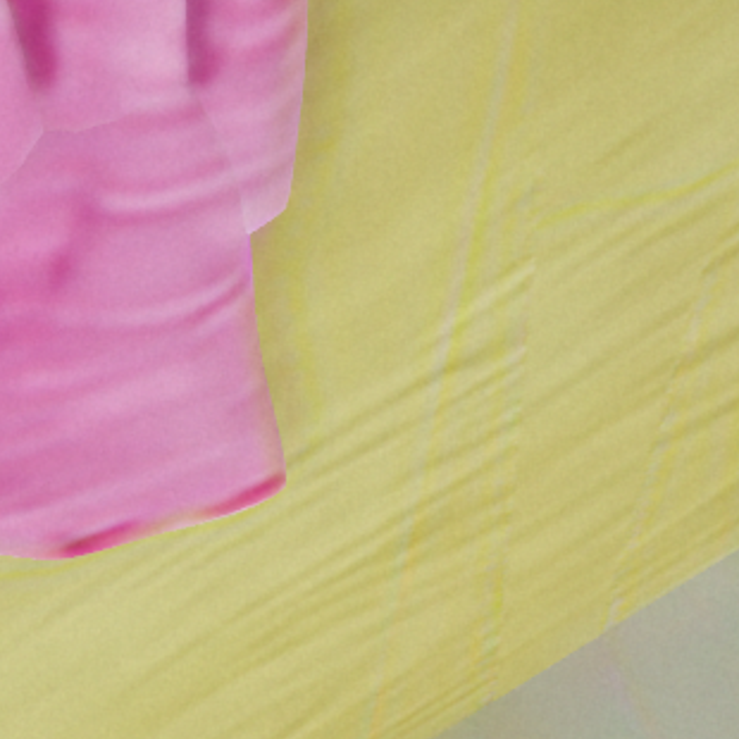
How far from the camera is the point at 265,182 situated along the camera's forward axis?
257 mm

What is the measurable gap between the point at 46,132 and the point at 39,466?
0.07 meters

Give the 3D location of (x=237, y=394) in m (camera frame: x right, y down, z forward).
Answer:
(-0.020, 0.004, 0.293)

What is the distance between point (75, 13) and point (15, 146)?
21 mm

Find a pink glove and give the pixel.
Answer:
[41, 318]

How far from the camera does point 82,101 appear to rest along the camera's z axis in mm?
232

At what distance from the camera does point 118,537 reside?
312mm

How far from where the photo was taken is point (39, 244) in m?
0.25

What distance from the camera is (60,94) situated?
0.23m

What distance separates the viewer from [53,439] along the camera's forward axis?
282 millimetres

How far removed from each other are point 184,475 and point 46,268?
0.06 m

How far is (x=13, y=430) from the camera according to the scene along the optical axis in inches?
10.88

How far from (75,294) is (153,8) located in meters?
0.05

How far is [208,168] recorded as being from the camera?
0.816 feet

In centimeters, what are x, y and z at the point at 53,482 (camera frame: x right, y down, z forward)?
(-4.7, 1.7, 29.1)
